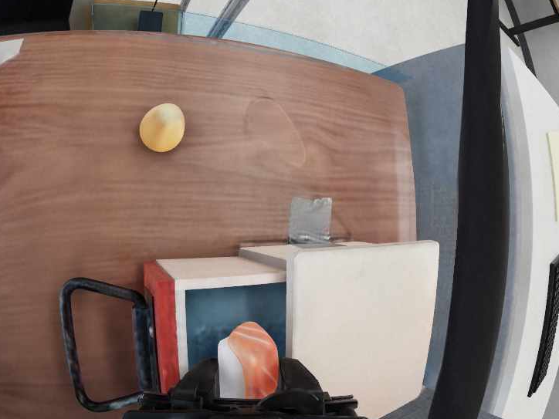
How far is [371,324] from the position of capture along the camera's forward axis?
20.2 centimetres

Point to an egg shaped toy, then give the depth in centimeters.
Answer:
(165, 124), 19.4 centimeters

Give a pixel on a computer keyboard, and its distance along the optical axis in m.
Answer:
(547, 341), 0.537 m

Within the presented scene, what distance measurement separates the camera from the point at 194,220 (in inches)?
9.57

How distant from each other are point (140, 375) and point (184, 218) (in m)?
0.122

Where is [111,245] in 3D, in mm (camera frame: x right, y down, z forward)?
(-124, 26, 211)

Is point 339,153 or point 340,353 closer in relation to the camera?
point 340,353

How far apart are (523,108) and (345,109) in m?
0.432

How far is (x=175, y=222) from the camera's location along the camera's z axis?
0.774ft

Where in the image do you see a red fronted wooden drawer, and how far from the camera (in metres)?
[154,330], 0.165 metres

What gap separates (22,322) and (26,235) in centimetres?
6.7

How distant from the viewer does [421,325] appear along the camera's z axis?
0.231m

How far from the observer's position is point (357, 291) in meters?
0.195

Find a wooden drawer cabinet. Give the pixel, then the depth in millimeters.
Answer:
(354,297), 193 millimeters

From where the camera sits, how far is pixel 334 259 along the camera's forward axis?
18.6 centimetres

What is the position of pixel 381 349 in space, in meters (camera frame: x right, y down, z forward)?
(0.076, 0.101, 0.208)

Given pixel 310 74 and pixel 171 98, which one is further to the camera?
pixel 310 74

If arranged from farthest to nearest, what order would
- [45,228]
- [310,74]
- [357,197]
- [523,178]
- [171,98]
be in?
[523,178], [357,197], [310,74], [171,98], [45,228]

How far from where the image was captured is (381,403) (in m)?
0.211

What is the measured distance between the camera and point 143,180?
225 mm

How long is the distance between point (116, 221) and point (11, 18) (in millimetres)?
406
